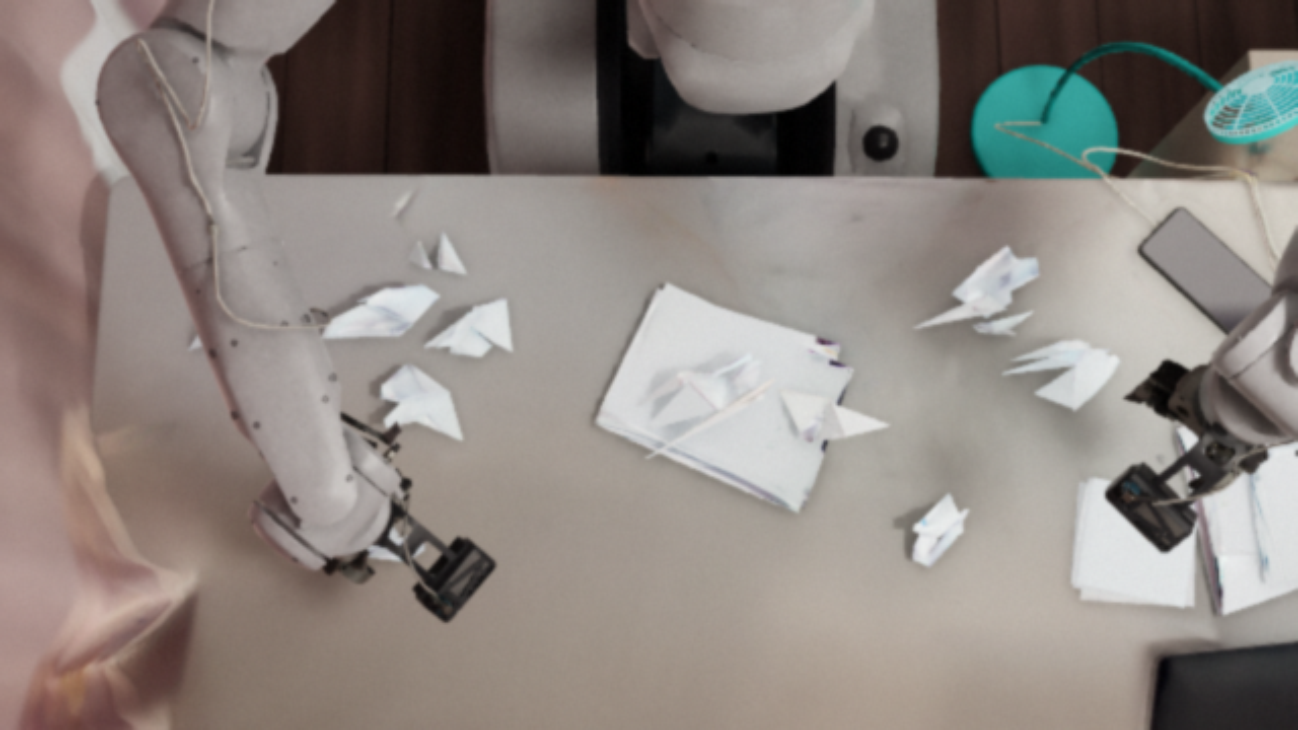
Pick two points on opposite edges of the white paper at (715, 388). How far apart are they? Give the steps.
Real span ≈ 12.0 cm
Opposite edges: (651, 422), (760, 365)
Span in pixels = sqrt((760 - 651)^2 + (422 - 365)^2) = 123 px
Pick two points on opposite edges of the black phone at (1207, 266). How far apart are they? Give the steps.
Real span ≈ 7.0 cm
Opposite edges: (1182, 294), (1226, 246)
Span in pixels = sqrt((1226 - 1182)^2 + (294 - 246)^2) = 65 px
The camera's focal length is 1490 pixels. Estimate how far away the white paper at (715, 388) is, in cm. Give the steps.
Distance from the camera = focal length * real span / span in pixels = 1490 * 12.0 / 123 = 145.4 cm
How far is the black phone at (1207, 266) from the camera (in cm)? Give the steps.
Distance from the camera = focal length * real span / span in pixels = 1490 * 7.0 / 65 = 160.5 cm
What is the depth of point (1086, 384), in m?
1.46
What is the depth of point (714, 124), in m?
2.02
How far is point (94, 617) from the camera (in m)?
1.20
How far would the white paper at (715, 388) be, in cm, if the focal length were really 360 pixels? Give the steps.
Distance from the camera = focal length * real span / span in pixels = 360 * 12.0 / 123 = 35.1 cm
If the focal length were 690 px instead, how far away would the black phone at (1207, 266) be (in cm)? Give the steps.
Distance from the camera = focal length * real span / span in pixels = 690 * 7.0 / 65 = 74.3 cm
